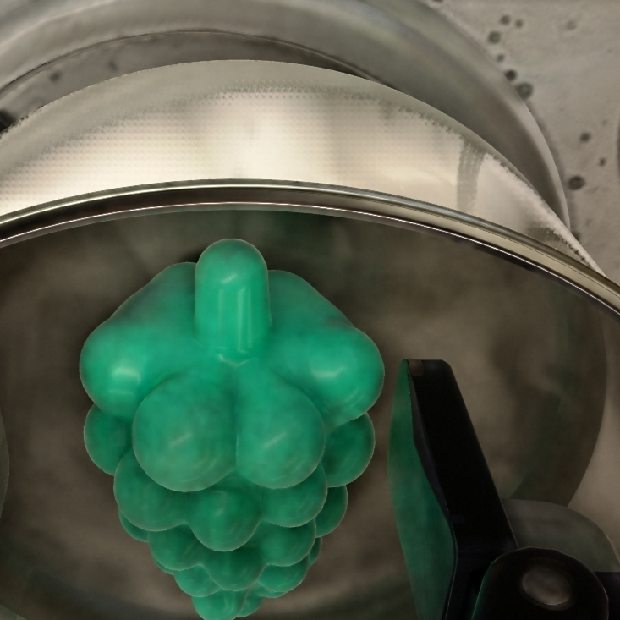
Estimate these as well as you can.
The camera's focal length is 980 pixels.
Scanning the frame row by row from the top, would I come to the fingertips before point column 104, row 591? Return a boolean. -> True
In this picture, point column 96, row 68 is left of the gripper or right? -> Left
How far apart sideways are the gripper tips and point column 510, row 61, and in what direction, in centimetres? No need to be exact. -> 5 centimetres right
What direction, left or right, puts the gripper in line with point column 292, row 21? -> Right
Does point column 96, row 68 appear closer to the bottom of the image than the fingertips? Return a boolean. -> False
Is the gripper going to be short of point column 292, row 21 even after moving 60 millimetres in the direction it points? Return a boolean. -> False
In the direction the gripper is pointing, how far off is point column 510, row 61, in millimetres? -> 43 millimetres
